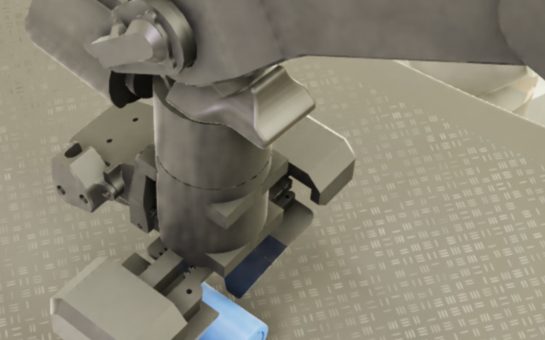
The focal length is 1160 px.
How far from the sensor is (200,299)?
1.941 feet

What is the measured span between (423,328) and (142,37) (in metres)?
0.323

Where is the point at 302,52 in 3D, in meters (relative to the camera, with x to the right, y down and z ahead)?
(0.011, -0.045, 0.440)

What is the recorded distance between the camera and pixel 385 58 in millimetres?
410

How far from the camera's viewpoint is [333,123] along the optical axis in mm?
819

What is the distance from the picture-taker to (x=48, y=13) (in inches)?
21.85

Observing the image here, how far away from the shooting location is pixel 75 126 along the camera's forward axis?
80.5 centimetres

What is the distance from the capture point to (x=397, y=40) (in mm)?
398

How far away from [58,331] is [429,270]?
260 mm

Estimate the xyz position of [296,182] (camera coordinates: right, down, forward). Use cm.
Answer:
(1.6, 0.9, 78.2)

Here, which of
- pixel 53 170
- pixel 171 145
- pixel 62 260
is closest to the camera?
pixel 171 145

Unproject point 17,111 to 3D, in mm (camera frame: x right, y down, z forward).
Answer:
(-178, -41, 811)

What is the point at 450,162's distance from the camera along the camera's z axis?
0.801 meters

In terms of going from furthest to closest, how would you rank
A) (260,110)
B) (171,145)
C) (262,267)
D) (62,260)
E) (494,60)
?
(62,260), (262,267), (171,145), (260,110), (494,60)

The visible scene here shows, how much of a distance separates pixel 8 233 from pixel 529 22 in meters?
0.475

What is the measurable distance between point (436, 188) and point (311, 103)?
0.289 metres

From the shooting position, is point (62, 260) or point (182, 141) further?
point (62, 260)

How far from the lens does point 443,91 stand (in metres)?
0.840

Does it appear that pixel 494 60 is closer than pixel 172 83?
Yes

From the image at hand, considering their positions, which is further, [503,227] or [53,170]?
[503,227]

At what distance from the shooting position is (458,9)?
1.212 feet

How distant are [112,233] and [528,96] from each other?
0.975 metres

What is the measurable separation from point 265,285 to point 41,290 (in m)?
0.138
